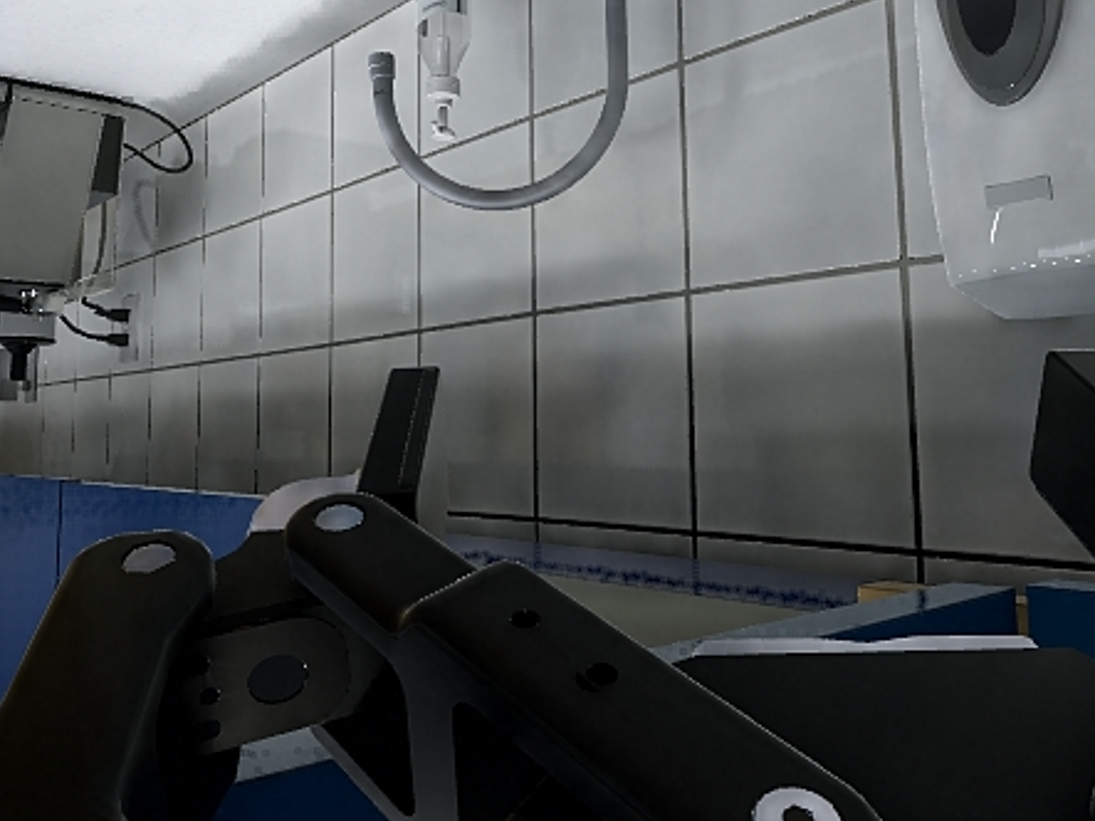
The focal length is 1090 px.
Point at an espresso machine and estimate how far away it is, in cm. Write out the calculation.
Location: (18, 246)
Endpoints: (31, 288), (41, 84)
Apparent size = sqrt((41 - 31)^2 + (288 - 84)^2) = 204 px
True size: about 30.1 cm
Depth = focal length * true size / apparent size = 1090 * 30.1 / 204 = 160.8 cm
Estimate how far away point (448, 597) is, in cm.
9.3
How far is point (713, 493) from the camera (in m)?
0.89
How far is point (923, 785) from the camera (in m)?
0.08
